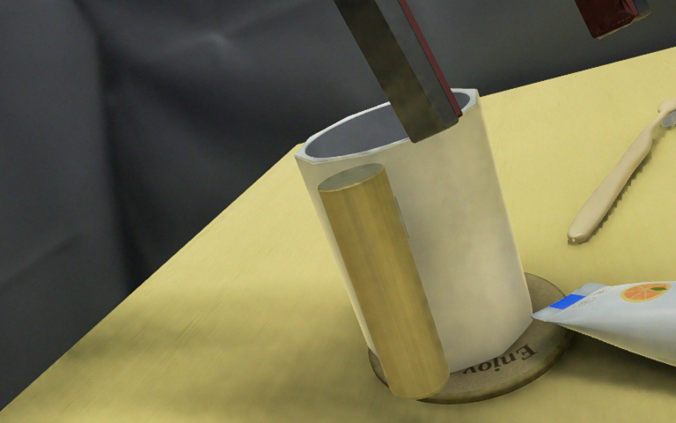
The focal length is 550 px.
When the wooden toothbrush near (613, 182) and the white mug near (454, 298) are compared by camera distance, the farther is the wooden toothbrush.
Looking through the camera, the white toothpaste tube near (598, 309) is about 20.8 cm away.
The actual distance between the white mug near (454, 298) and the white toothpaste tube near (598, 309) is close to 5.3 cm.
The distance of the spot at pixel (157, 216) from the spot at pixel (137, 252) is about 7.4 cm.
The picture puts the spot at pixel (547, 344) at a depth of 23.7 cm.
Relative to the camera, the spot at pixel (157, 216) sits at a depth of 101.6 cm.
The estimated distance from the spot at pixel (547, 344) to the wooden toothbrush near (613, 182) is 14.5 cm.
The spot at pixel (360, 351) lies at roughly 28.7 cm from the camera.
